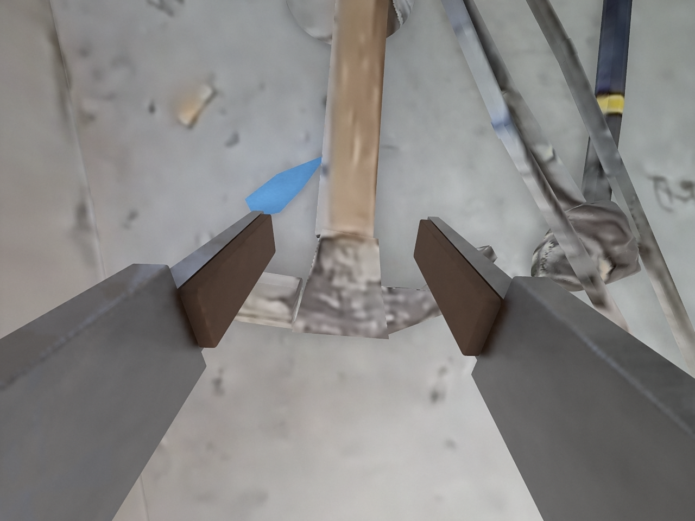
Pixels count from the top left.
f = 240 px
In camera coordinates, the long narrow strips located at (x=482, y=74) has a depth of 4.0 in.
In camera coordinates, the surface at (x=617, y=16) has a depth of 5.2 in.
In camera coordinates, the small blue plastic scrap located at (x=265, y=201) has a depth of 5.1 in.
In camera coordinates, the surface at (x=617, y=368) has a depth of 1.0 in.
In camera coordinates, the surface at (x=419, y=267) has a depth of 3.2 in.
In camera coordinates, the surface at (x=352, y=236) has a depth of 4.1 in.
